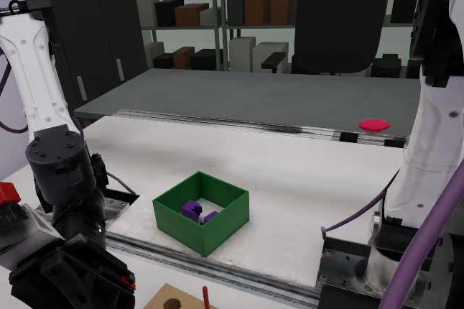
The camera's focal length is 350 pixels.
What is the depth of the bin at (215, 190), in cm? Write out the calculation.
Physical size ≈ 15.4 cm
Opposite edges: (170, 236), (231, 184)
Apparent size = √((231 − 170)² + (236 − 184)²) = 80 px
Distance from the camera = focal length × physical size / apparent size = 350 × 15.4 / 80 = 67.4 cm
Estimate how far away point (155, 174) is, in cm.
88.1
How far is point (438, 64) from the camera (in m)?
0.29
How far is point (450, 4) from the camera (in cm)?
24.3
